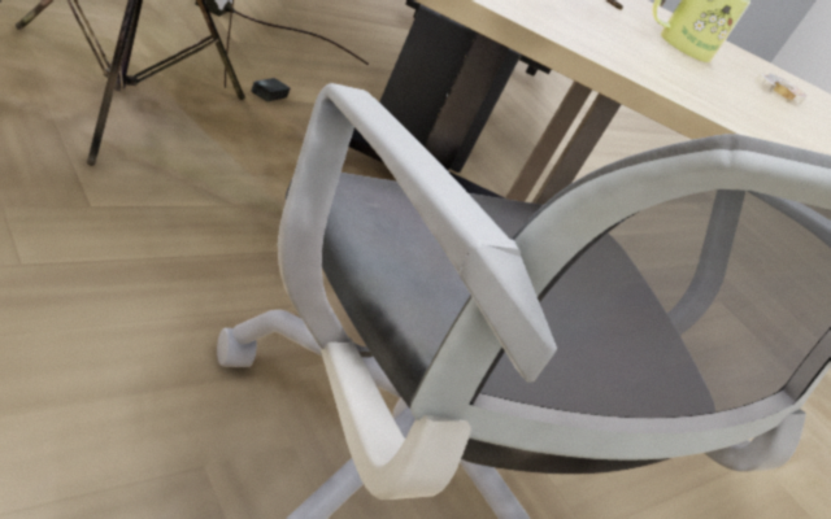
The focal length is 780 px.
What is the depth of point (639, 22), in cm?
116.4
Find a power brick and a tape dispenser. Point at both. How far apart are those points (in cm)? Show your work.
Power brick: at (268, 90), depth ≈ 193.7 cm
Tape dispenser: at (764, 83), depth ≈ 115.2 cm
Offset in the image plane ≈ 89.2 cm
Depth offset = 193.7 − 115.2 = 78.5 cm
Distance = √(offset in the image plane² + depth offset²) = √(89.2² + 78.5²) = 118.8 cm
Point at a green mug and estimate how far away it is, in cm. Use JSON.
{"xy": [716, 17], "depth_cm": 109.0}
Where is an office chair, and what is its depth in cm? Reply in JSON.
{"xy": [630, 278], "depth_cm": 57.6}
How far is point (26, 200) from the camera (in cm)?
133.3
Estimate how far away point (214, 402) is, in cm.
116.9
